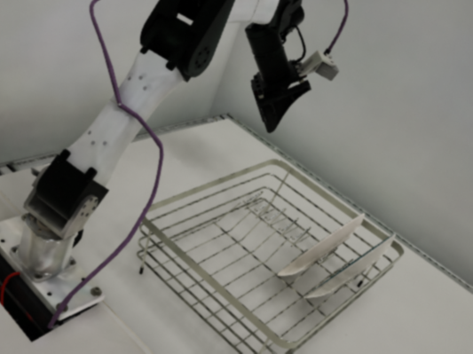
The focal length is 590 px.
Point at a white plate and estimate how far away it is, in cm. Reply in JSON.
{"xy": [368, 255], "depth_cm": 90.7}
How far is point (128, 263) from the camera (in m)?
0.976
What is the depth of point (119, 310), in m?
0.885
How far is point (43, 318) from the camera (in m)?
0.817
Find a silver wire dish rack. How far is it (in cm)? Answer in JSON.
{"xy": [260, 326], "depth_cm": 79.4}
